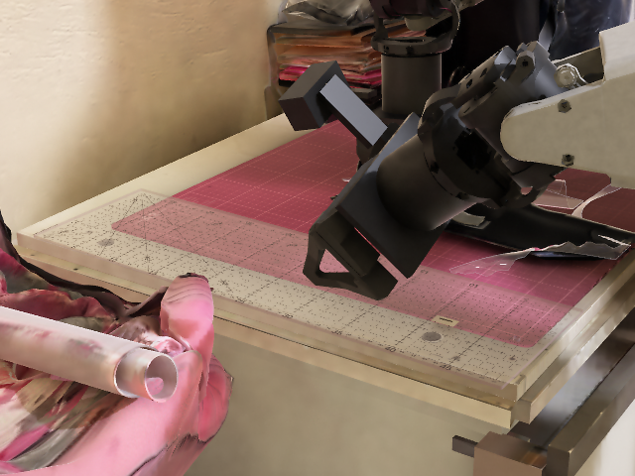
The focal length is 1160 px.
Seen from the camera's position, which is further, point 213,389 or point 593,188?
point 593,188

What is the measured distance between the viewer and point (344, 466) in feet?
3.330

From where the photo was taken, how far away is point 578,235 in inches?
42.10

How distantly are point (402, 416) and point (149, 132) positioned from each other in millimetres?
548

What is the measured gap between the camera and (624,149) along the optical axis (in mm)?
613

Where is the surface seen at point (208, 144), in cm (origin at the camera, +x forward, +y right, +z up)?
(145.1, -13.6, 11.8)

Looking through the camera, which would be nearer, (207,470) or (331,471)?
(331,471)

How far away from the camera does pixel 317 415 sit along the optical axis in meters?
1.012

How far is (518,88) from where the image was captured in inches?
24.74

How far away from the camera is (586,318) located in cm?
97.4

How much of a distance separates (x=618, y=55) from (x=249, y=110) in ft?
3.066

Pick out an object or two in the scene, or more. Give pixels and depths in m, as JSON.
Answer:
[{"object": "pale pink rolled sheet", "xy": [43, 353], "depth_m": 0.824}, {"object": "folded tan sheet", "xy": [354, 39], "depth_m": 1.407}, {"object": "clear plastic sheet", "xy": [494, 264], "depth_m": 0.990}]

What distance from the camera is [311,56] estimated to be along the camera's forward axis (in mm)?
1470

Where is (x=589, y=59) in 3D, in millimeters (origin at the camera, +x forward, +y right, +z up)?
(679, 161, 106)

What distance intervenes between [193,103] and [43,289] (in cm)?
45.5

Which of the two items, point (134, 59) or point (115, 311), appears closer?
point (115, 311)

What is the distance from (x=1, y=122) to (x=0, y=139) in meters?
0.017

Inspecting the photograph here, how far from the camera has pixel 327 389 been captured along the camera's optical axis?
995 mm
